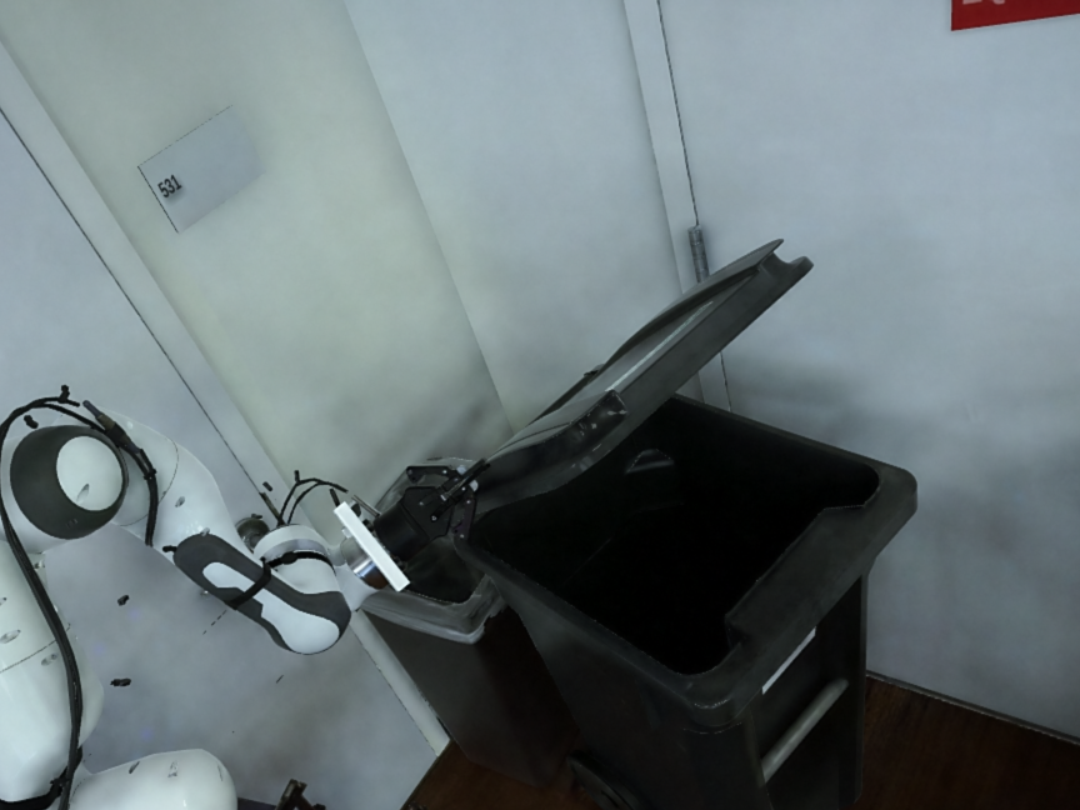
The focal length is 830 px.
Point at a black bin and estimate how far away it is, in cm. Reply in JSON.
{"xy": [673, 585], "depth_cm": 177.6}
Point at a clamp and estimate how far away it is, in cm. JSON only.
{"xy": [295, 791], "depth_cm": 117.1}
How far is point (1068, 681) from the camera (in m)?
1.544
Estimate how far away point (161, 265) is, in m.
1.321
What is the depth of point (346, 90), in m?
1.519
